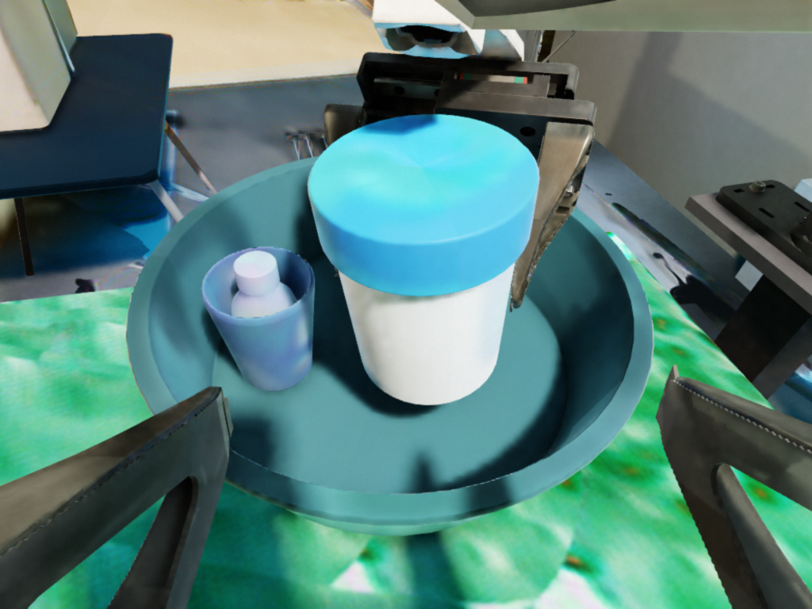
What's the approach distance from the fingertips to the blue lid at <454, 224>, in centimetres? That'd be 6.9 centimetres.
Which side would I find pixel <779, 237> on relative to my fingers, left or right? Right, that's it.
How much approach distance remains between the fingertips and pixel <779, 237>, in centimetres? 29.9 centimetres along the approach axis.
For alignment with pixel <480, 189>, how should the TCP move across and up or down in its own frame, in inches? Aligning the claw with pixel <480, 189> in the gripper's frame takes 0.7 inches to the right and 0.9 inches up.
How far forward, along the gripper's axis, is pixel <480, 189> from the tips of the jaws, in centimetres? It's 8.7 centimetres.
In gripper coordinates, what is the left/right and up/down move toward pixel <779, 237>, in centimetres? Move the gripper 29.7 centimetres to the right and 7.3 centimetres down.
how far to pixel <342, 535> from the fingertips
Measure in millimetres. I estimate 161 millimetres.
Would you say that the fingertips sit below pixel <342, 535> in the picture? No.
